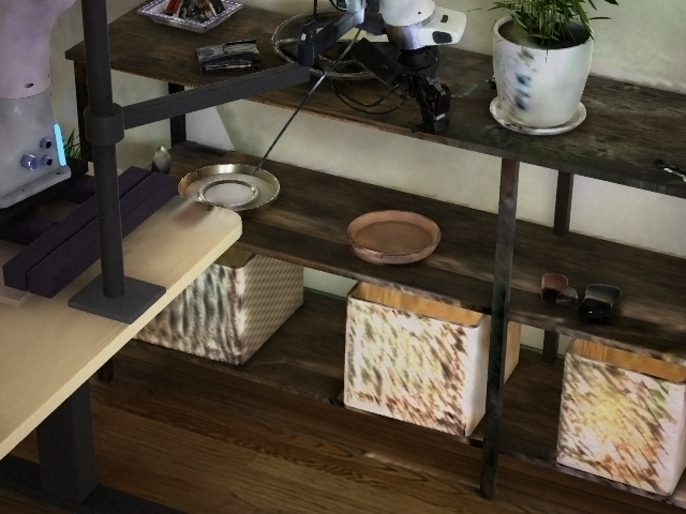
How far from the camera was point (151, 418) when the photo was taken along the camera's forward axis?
11.202 feet

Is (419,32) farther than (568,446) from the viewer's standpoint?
No

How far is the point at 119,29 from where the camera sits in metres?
3.234

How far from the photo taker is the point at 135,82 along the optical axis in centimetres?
357.7

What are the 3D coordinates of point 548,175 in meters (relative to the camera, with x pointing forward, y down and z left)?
(3.230, -0.159, -0.398)

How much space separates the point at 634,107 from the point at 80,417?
3.712 ft

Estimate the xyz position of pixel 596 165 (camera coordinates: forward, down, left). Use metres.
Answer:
(2.764, -0.152, -0.421)

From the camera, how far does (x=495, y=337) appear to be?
301.0cm

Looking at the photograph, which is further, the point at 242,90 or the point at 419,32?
the point at 419,32

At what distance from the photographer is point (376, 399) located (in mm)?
3214

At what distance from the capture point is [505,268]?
2.929 metres

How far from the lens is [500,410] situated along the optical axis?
3102mm

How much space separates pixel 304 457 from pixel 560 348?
22.44 inches

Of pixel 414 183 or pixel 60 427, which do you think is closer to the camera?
pixel 60 427

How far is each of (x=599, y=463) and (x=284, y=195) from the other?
0.832 m

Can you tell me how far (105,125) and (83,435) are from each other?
884 millimetres

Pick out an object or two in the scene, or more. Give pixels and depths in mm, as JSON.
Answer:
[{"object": "clay saucer", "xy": [387, 245], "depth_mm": 3176}, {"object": "black wallet", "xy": [234, 58], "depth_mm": 3062}, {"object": "glossy black rounded block", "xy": [595, 298], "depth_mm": 2990}, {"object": "shallow rectangular tray", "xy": [149, 11], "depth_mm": 3250}, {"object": "plant saucer", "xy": [503, 120], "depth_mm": 2871}, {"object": "potted plant", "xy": [551, 88], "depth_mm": 2804}]

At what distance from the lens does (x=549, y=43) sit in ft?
8.811
